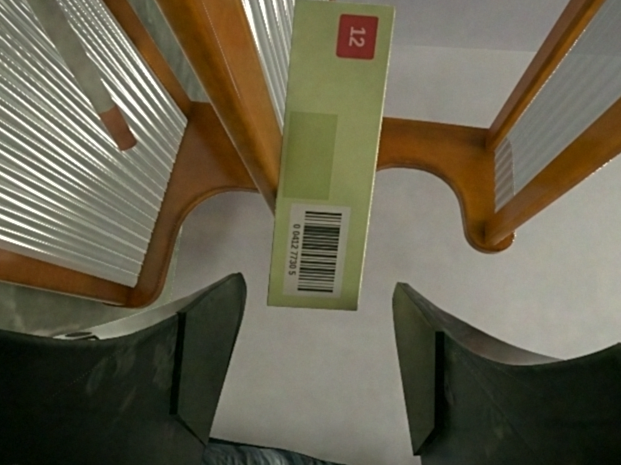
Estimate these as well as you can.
Say how far the tool tip is from the light green carton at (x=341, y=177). A rough figure will do. Reply in plain English. 4 centimeters away.
Looking at this frame, how far are the fingertips from the surface at (x=144, y=262)? A rough figure will do. Reply in plain English. Around 19 centimeters to the surface at (x=144, y=262).
How far does the surface at (x=349, y=45) sit to either side of the jaws? A rough figure will do. Reply in plain English. Maybe 1 centimeter right.
Robot, how far are your fingertips from the surface at (x=328, y=342)? A rough figure will do. Reply in plain English. Approximately 25 centimeters.
